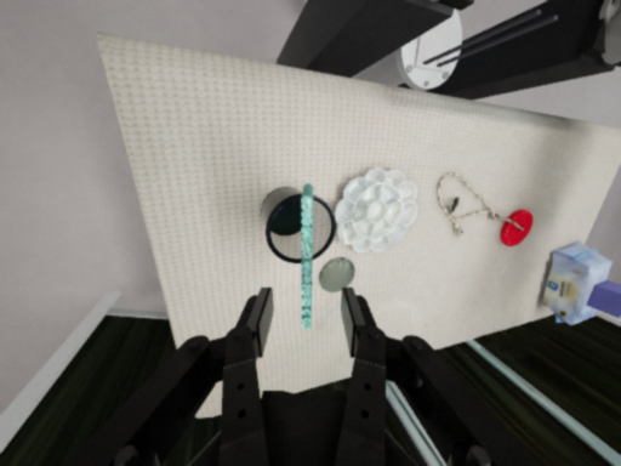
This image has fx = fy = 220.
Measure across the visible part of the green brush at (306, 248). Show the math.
True size ≈ 13.0 cm
Edge pixels: (305, 328), (307, 183)
Size in pixels = √((307 − 305)² + (328 − 183)²) = 145 px
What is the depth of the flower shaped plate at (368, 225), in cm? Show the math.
True size ≈ 15.7 cm
Edge pixels: (352, 246), (400, 171)
Size in pixels = √((400 − 352)² + (246 − 171)²) = 89 px
Depth = focal length × true size ÷ size in pixels = 220 × 15.7 ÷ 89 = 38.8 cm
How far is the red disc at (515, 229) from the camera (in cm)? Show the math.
True size ≈ 9.6 cm
Edge pixels: (507, 246), (525, 210)
Size in pixels = √((525 − 507)² + (246 − 210)²) = 40 px
Depth = focal length × true size ÷ size in pixels = 220 × 9.6 ÷ 40 = 52.8 cm
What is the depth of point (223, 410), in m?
0.070
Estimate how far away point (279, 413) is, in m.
0.074
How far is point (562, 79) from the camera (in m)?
0.572
